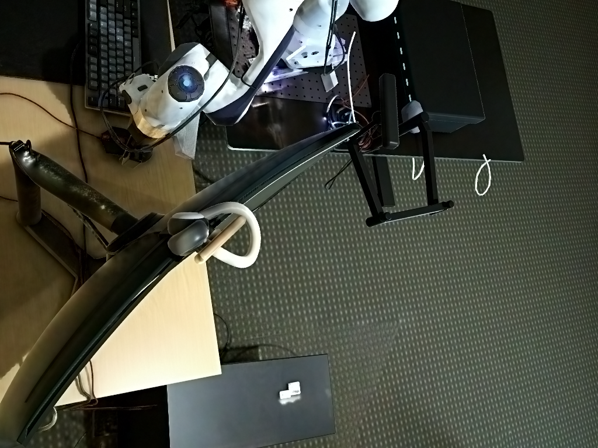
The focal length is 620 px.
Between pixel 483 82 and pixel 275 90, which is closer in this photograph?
pixel 275 90

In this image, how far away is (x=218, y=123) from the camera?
125.9 centimetres

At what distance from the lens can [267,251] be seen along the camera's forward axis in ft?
8.09

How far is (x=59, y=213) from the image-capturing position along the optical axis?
1.32 meters

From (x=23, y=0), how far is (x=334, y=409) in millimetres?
1793

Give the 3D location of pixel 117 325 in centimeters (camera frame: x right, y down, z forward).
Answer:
(-22.5, 12.6, 77.4)

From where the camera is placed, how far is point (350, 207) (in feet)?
8.98

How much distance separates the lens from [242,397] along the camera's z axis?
5.803 feet

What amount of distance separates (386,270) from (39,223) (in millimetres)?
1764

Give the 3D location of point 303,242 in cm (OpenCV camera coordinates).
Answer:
(1.8, 7.6, 256.5)

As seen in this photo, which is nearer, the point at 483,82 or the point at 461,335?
the point at 483,82

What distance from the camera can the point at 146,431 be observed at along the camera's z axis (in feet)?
5.83

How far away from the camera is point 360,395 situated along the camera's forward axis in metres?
2.53

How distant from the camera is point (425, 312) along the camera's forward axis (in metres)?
2.82

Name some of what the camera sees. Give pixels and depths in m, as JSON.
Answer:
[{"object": "monitor", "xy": [113, 277], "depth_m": 0.859}]

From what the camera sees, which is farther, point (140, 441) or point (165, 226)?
point (140, 441)

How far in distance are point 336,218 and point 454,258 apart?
2.251 ft

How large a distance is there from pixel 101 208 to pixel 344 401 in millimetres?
1717
